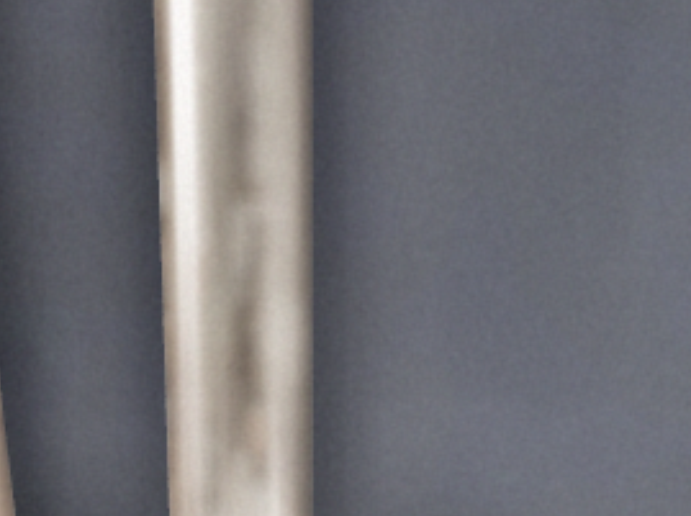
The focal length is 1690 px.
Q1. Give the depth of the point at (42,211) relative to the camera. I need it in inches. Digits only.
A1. 6.3

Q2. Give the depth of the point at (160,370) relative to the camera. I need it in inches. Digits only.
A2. 6.5

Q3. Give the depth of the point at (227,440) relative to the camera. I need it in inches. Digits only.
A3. 6.0

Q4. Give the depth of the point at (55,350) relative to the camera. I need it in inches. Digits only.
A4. 6.5

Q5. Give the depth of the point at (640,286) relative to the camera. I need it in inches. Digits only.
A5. 6.4

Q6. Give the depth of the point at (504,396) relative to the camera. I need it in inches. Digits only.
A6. 6.6

